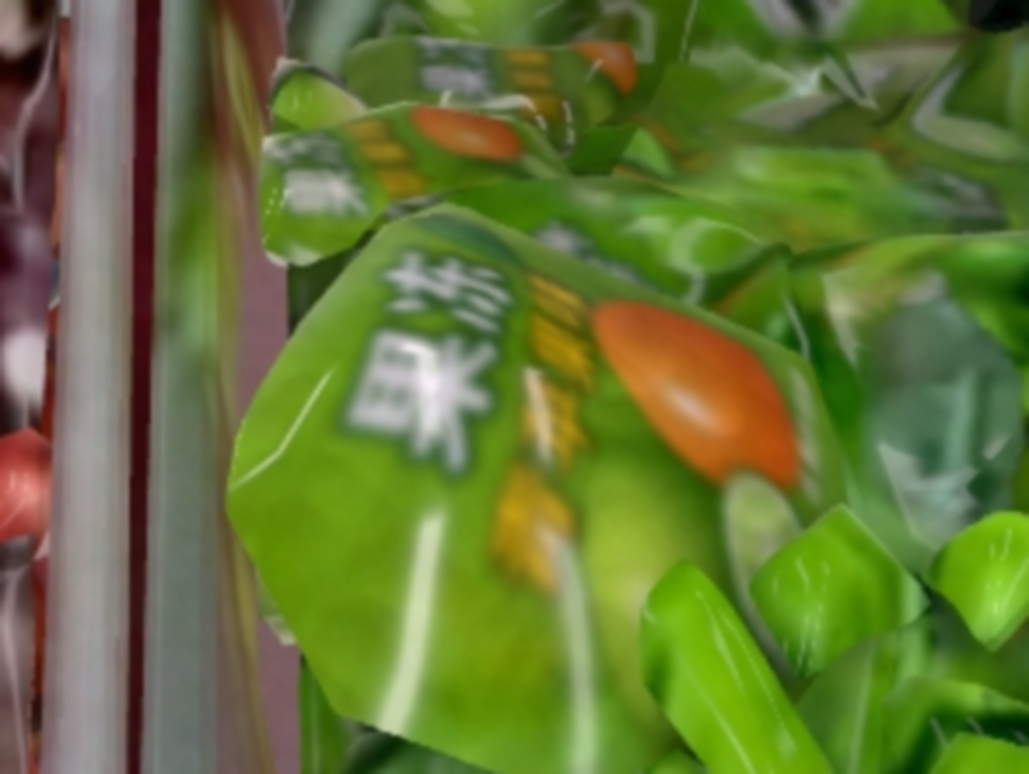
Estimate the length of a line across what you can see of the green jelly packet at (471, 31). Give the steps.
Physical size ≈ 9.0 cm
Endpoints: (287, 31), (695, 31)
Apparent size = 695 - 287 = 408 px
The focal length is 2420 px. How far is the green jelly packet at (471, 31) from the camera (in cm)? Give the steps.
Distance from the camera = focal length · physical size / apparent size = 2420 · 9.0 / 408 = 53.4 cm
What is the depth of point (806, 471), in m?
0.414
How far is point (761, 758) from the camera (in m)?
0.368
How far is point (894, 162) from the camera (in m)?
0.514
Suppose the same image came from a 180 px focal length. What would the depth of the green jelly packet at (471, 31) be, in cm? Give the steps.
Distance from the camera = focal length · physical size / apparent size = 180 · 9.0 / 408 = 4.0 cm
